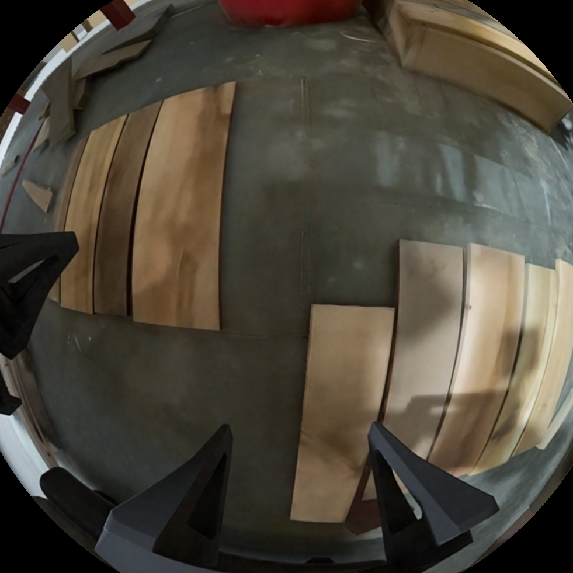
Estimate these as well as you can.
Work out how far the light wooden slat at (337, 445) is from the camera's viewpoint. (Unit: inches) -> 5.5
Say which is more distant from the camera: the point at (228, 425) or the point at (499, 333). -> point at (499, 333)
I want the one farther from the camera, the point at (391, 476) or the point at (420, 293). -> point at (420, 293)
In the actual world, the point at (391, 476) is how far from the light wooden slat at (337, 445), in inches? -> 2.7
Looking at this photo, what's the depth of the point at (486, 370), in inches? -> 5.0
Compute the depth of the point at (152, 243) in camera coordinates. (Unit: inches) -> 6.1
